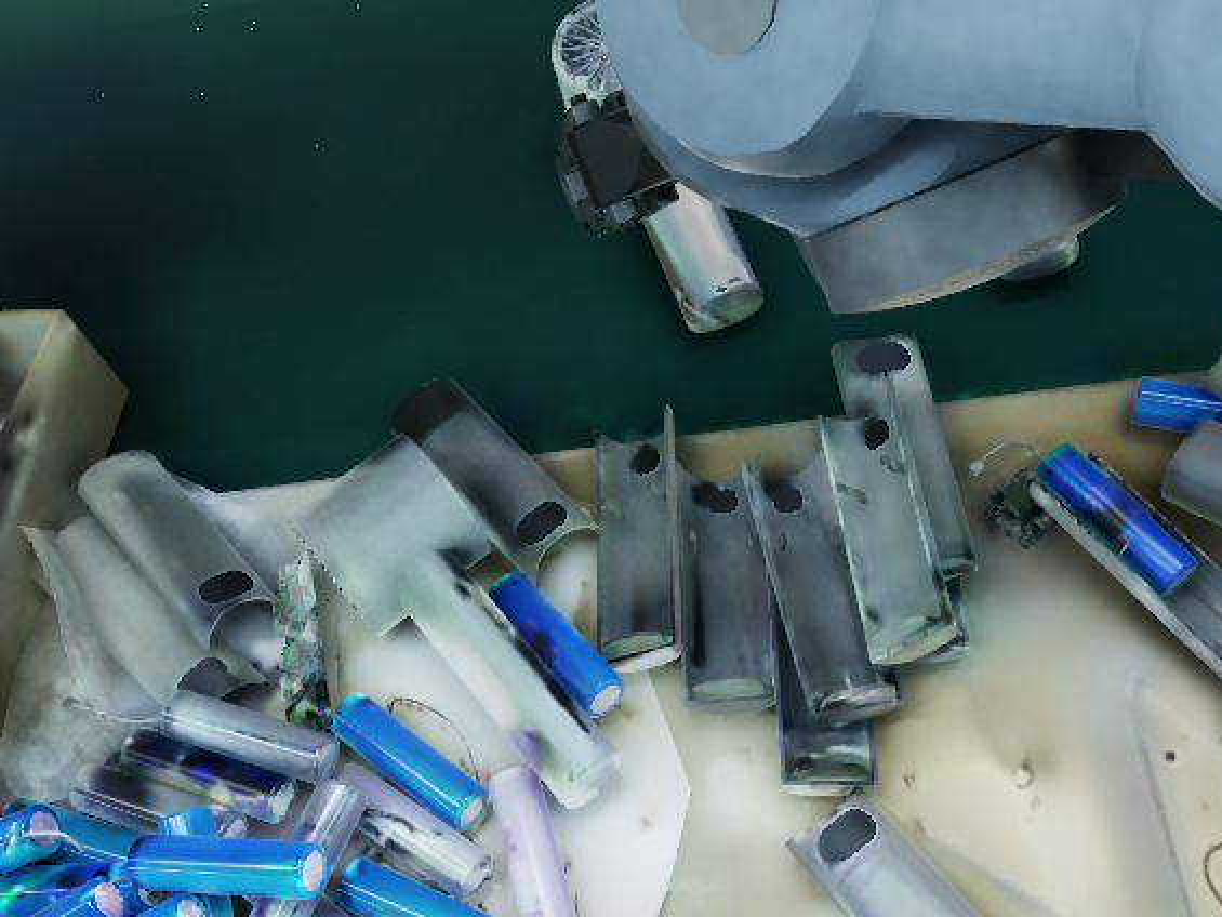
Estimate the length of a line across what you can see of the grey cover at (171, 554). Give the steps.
Physical size: about 3.3 cm
Edge pixels: (145, 576), (211, 522)
Size in the image = sqrt((211 - 145)^2 + (576 - 522)^2) = 85 px
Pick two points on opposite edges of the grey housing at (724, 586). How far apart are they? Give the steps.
Physical size: about 3.2 cm
Edge pixels: (679, 588), (767, 586)
Size in the image = sqrt((767 - 679)^2 + (588 - 586)^2) = 88 px
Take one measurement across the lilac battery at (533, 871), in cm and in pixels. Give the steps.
Physical size: about 1.8 cm
Edge pixels: (510, 877), (562, 865)
Size in the image = sqrt((562 - 510)^2 + (877 - 865)^2) = 53 px
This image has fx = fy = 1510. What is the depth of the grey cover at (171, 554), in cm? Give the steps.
Distance = focal length * physical size / size in the image = 1510 * 3.3 / 85 = 58.6 cm
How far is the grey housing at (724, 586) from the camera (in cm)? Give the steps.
Distance = focal length * physical size / size in the image = 1510 * 3.2 / 88 = 54.9 cm
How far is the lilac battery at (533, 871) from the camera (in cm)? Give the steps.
Distance = focal length * physical size / size in the image = 1510 * 1.8 / 53 = 51.3 cm
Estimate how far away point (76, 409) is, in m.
0.611
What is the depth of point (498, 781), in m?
0.519
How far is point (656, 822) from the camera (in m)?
0.523
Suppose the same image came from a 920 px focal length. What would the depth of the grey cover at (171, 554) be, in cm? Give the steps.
Distance = focal length * physical size / size in the image = 920 * 3.3 / 85 = 35.7 cm
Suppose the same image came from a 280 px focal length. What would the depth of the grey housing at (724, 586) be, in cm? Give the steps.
Distance = focal length * physical size / size in the image = 280 * 3.2 / 88 = 10.2 cm
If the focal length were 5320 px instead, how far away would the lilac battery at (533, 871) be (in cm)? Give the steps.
Distance = focal length * physical size / size in the image = 5320 * 1.8 / 53 = 180.7 cm
